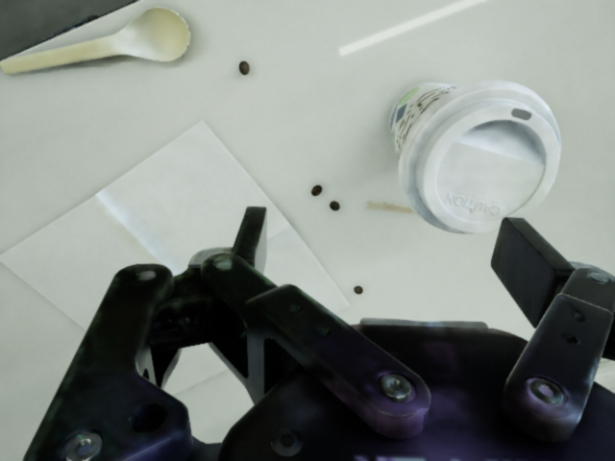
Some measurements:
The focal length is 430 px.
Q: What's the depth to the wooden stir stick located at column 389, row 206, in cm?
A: In camera coordinates, the wooden stir stick located at column 389, row 206 has a depth of 38.5 cm.
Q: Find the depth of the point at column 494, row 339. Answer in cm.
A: In camera coordinates, the point at column 494, row 339 has a depth of 9.5 cm.
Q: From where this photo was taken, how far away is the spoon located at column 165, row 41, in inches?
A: Looking through the camera, the spoon located at column 165, row 41 is about 12.4 in away.
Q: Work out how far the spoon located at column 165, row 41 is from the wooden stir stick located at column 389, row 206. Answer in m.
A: Measured in 3D, the distance from the spoon located at column 165, row 41 to the wooden stir stick located at column 389, row 206 is 0.224 m.
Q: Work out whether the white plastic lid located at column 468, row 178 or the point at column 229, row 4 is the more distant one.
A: Of the white plastic lid located at column 468, row 178 and the point at column 229, row 4, the more remote from the camera is the point at column 229, row 4.
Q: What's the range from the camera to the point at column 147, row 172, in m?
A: The point at column 147, row 172 appears at a camera distance of 0.363 m.
